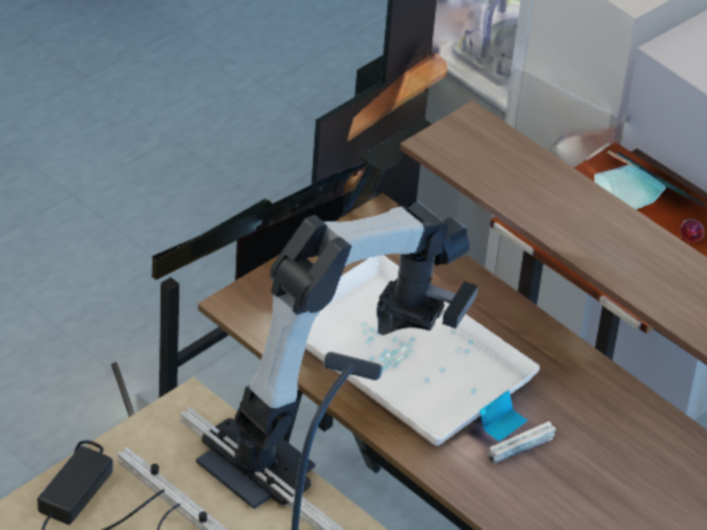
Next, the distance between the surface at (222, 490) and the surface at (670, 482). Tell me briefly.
About 0.73 meters.
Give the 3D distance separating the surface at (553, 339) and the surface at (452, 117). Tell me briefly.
It comes to 0.51 meters.
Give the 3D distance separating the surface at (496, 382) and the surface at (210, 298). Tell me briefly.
Around 0.52 meters, point to point.
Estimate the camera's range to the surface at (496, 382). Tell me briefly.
It's roughly 4.26 meters from the lens.
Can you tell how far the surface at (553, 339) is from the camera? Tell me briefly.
About 4.35 meters from the camera.
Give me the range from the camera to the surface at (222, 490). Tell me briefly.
The depth is 4.15 meters.
